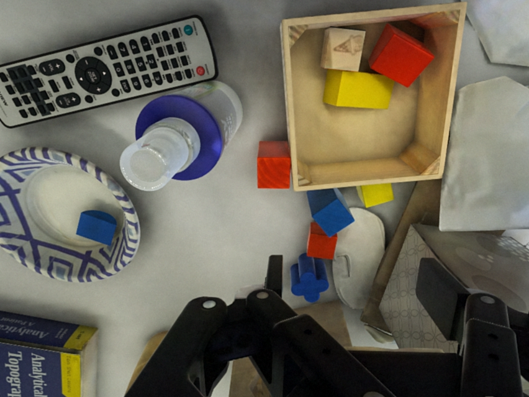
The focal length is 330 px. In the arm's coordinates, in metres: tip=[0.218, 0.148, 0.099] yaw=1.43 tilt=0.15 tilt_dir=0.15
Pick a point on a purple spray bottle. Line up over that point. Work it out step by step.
Purple spray bottle: at (205, 120)
Where the gripper would land: (311, 161)
Error right in the picture ≈ -0.078 m
Error up in the picture ≈ 0.064 m
Picture right, in the arm's axes = (cos(yaw), sin(yaw)) = (cos(1.43), sin(1.43)) = (0.140, 0.990)
Picture up, in the arm's axes = (-sin(yaw), cos(yaw)) = (-0.990, 0.140)
Move = error right × picture right + error up × picture up = -0.078 × (0.140, 0.990) + 0.064 × (-0.990, 0.140) = (-0.074, -0.068) m
Target = tip + move = (0.218, 0.148) + (-0.074, -0.068) = (0.144, 0.080) m
Length of the move = √((-0.074)² + (-0.068)²) = 0.100 m
Lined up before moving (within 0.02 m)? 0.100 ≥ 0.02, so no
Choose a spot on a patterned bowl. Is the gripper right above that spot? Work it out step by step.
Patterned bowl: at (28, 179)
Where the gripper would land: (311, 161)
Error right in the picture ≈ -0.286 m
Error up in the picture ≈ -0.019 m
Picture right, in the arm's axes = (cos(yaw), sin(yaw)) = (cos(1.43), sin(1.43)) = (0.140, 0.990)
Picture up, in the arm's axes = (-sin(yaw), cos(yaw)) = (-0.990, 0.140)
Move = error right × picture right + error up × picture up = -0.286 × (0.140, 0.990) + (-0.019) × (-0.990, 0.140) = (-0.021, -0.286) m
Target = tip + move = (0.218, 0.148) + (-0.021, -0.286) = (0.197, -0.138) m
Length of the move = √((-0.021)² + (-0.286)²) = 0.287 m
Lined up (within 0.02 m)? 0.287 ≥ 0.02, so no
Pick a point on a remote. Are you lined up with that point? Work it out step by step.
Remote: at (20, 94)
Where the gripper would land: (311, 161)
Error right in the picture ≈ -0.259 m
Error up in the picture ≈ 0.062 m
Picture right, in the arm's axes = (cos(yaw), sin(yaw)) = (cos(1.43), sin(1.43)) = (0.140, 0.990)
Picture up, in the arm's axes = (-sin(yaw), cos(yaw)) = (-0.990, 0.140)
Move = error right × picture right + error up × picture up = -0.259 × (0.140, 0.990) + 0.062 × (-0.990, 0.140) = (-0.098, -0.248) m
Target = tip + move = (0.218, 0.148) + (-0.098, -0.248) = (0.120, -0.100) m
Length of the move = √((-0.098)² + (-0.248)²) = 0.267 m
Lined up (within 0.02 m)? 0.267 ≥ 0.02, so no
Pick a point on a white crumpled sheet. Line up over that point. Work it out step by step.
White crumpled sheet: at (502, 199)
Where the gripper would land: (311, 161)
Error right in the picture ≈ 0.151 m
Error up in the picture ≈ -0.006 m
Picture right, in the arm's axes = (cos(yaw), sin(yaw)) = (cos(1.43), sin(1.43)) = (0.140, 0.990)
Picture up, in the arm's axes = (-sin(yaw), cos(yaw)) = (-0.990, 0.140)
Move = error right × picture right + error up × picture up = 0.151 × (0.140, 0.990) + (-0.006) × (-0.990, 0.140) = (0.027, 0.149) m
Target = tip + move = (0.218, 0.148) + (0.027, 0.149) = (0.245, 0.297) m
Length of the move = √(0.027² + 0.149²) = 0.151 m
Lined up before moving (within 0.02 m)? 0.151 ≥ 0.02, so no
